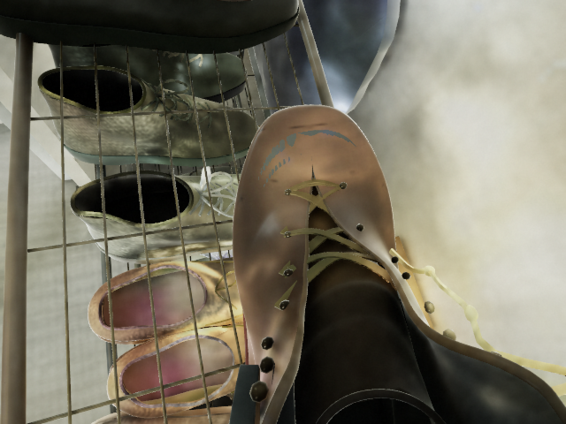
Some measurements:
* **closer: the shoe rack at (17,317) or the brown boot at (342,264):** brown boot
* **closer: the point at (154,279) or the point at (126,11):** point at (126,11)
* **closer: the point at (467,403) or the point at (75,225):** point at (467,403)
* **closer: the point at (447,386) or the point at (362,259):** point at (447,386)
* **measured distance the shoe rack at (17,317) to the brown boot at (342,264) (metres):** 0.219
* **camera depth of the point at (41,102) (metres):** 0.519
